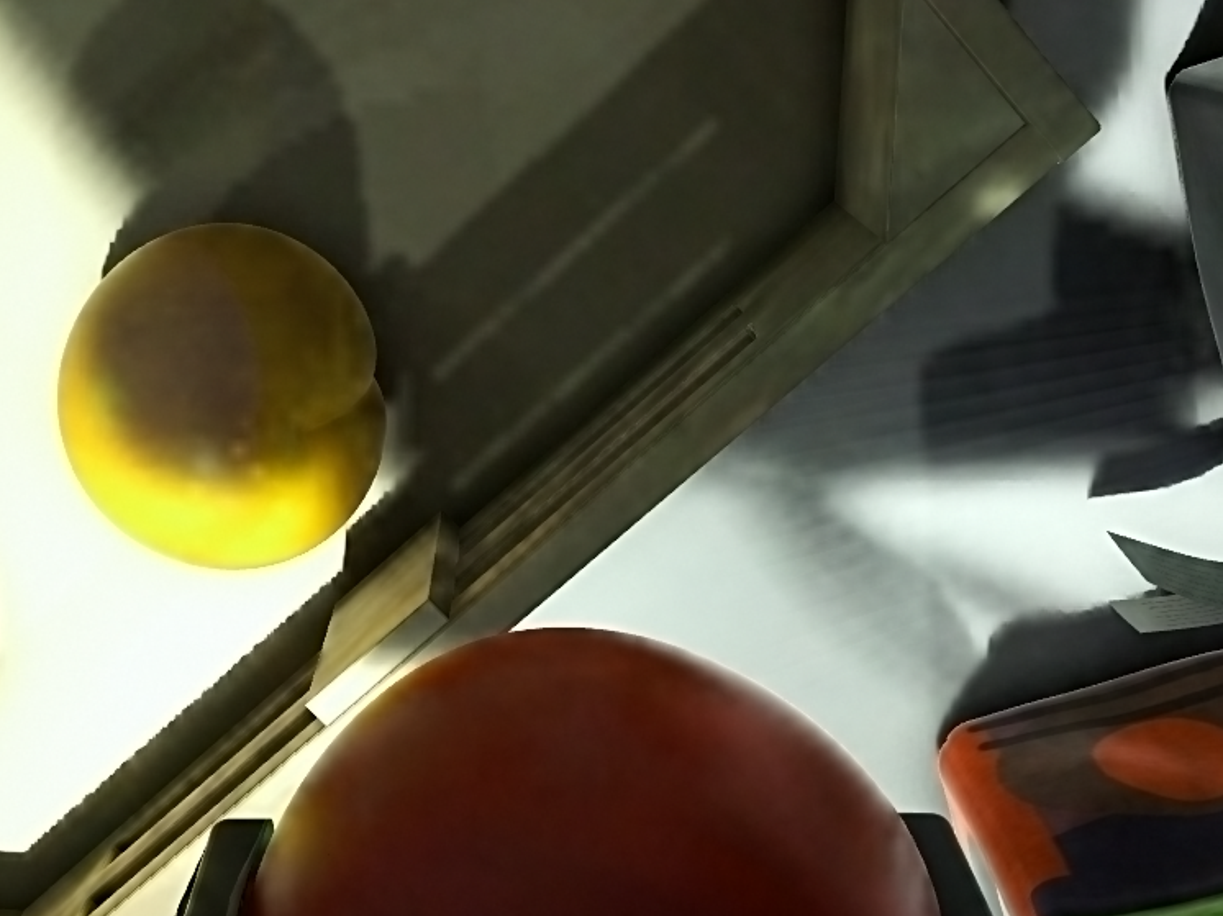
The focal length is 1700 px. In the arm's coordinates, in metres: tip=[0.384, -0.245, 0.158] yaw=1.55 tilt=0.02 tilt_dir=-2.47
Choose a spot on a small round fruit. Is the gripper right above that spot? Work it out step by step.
Small round fruit: pixel (166, 369)
Where the gripper would land: (557, 497)
Gap right in the picture ≈ -0.065 m
Gap up in the picture ≈ 0.041 m
Picture right, in the arm's axes = (cos(yaw), sin(yaw)) = (cos(1.55), sin(1.55)) = (0.021, 1.000)
Picture up, in the arm's axes = (-sin(yaw), cos(yaw)) = (-1.000, 0.021)
Move = gap right × picture right + gap up × picture up = -0.065 × (0.021, 1.000) + 0.041 × (-1.000, 0.021) = (-0.042, -0.064) m
Goal = tip + move = (0.384, -0.245) + (-0.042, -0.064) = (0.342, -0.309) m
Distance to move = √((-0.042)² + (-0.064)²) = 0.077 m
Lined up (within 0.02 m)? 0.077 ≥ 0.02, so no
